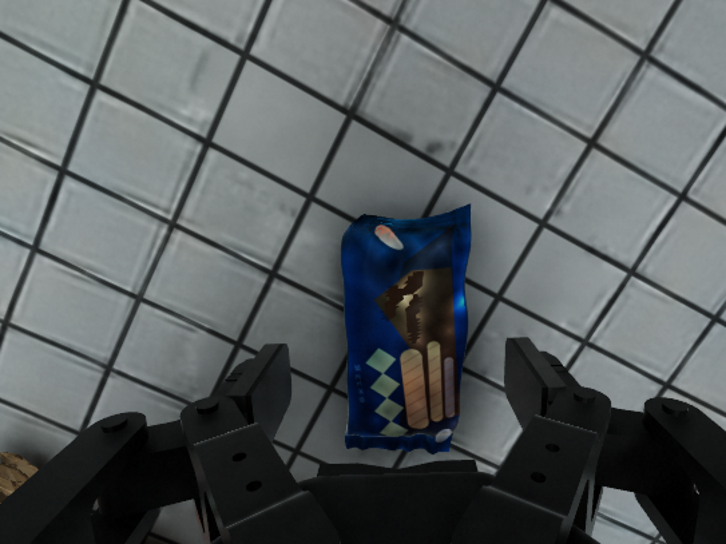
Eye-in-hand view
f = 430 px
Query: In this picture, how far from the camera is the blue snack packet near <415, 289>?
a) 0.078 meters b) 0.168 meters
Result: b
Query: Does the spot at pixel <473, 529> appear closer to the camera than the spot at pixel <324, 3> in this picture?
a) Yes b) No
Result: a
Query: Range to the spot at pixel <575, 529>?
a) 0.066 meters b) 0.033 meters
Result: a
Query: Depth reading at the spot at pixel <100, 66>?
a) 0.178 meters b) 0.092 meters c) 0.047 meters
Result: a
Query: Calculate the distance from the blue snack packet near <415, 289> to the spot at pixel <372, 527>.
a) 0.039 meters b) 0.064 meters c) 0.106 meters
Result: c
Query: Is the spot at pixel <194, 517> at less than 0.47 meters from the camera?
a) No b) Yes
Result: b
